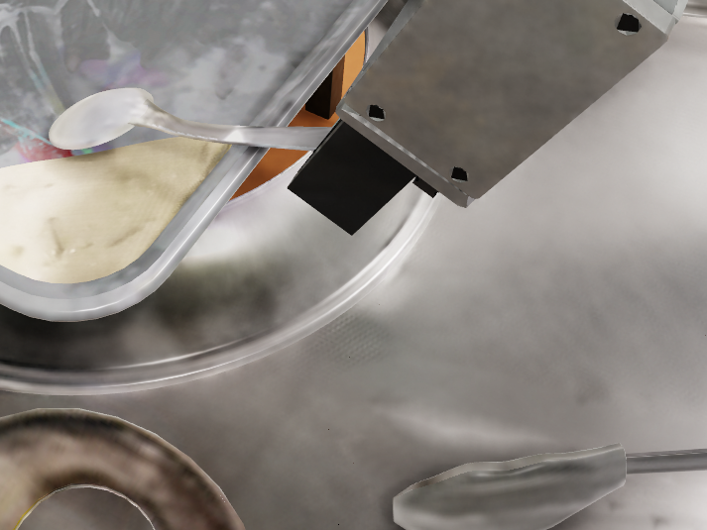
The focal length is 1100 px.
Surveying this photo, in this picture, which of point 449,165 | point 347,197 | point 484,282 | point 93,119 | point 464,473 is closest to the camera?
point 449,165

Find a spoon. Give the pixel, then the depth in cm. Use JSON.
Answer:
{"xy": [77, 129], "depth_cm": 44.5}

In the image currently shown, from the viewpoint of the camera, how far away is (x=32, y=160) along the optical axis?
0.460 m

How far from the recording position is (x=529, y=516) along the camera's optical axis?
41.9 centimetres

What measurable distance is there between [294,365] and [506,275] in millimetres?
109

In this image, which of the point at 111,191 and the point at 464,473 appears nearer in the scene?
the point at 464,473

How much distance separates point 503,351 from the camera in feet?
1.595

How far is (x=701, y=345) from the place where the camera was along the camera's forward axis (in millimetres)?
495

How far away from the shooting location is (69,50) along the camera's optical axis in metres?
0.500

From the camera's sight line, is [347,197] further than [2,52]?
No

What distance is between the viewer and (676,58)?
60.5 centimetres

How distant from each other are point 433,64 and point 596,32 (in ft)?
0.137

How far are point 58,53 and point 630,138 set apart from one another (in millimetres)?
287

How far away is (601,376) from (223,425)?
0.163 meters

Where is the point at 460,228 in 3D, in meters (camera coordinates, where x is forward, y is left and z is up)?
(0.525, -0.051, 0.017)

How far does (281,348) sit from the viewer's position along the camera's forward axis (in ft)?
1.570

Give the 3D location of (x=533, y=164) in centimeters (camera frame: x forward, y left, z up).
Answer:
(55.2, -9.0, 5.0)

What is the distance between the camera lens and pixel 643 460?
1.390 ft
